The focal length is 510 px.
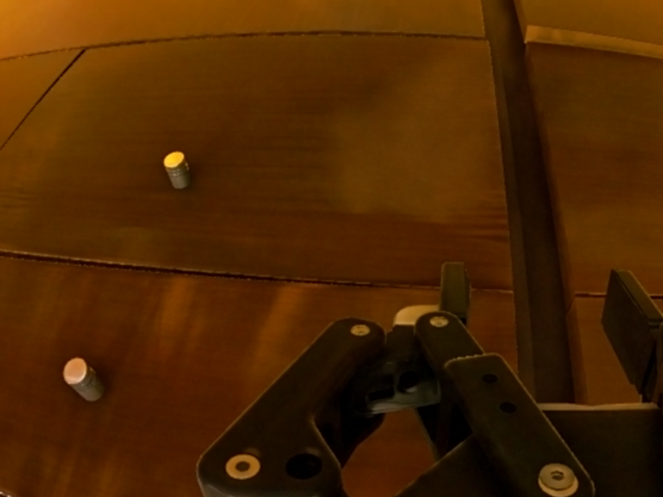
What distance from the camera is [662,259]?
0.210m

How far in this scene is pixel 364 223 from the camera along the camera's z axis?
0.241m

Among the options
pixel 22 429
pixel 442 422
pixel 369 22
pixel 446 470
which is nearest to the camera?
pixel 446 470

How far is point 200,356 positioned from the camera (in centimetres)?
20.5

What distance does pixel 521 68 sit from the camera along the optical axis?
34.5 centimetres

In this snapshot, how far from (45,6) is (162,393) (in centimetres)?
53.7

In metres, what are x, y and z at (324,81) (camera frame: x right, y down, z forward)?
(-0.006, -0.108, 0.323)

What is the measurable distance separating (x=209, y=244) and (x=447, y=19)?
261mm

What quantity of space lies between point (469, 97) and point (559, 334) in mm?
160

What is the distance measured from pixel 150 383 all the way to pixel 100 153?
16.9 cm

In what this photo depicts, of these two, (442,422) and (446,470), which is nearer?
(446,470)

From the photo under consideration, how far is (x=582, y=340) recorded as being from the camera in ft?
0.626

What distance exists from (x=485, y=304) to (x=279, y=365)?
0.286ft

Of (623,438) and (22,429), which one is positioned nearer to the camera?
(623,438)

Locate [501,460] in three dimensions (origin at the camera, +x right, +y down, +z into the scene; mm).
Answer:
(25, 33, 72)

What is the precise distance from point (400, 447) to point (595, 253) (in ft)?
0.424

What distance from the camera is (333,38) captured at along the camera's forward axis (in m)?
0.360

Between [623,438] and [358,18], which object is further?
[358,18]

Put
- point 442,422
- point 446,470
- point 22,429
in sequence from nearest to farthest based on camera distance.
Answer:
1. point 446,470
2. point 442,422
3. point 22,429

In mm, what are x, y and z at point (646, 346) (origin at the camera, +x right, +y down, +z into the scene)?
(81, 27, 114)

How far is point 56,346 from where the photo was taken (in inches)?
8.50

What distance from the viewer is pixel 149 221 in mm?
258

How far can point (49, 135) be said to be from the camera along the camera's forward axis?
32.5 centimetres
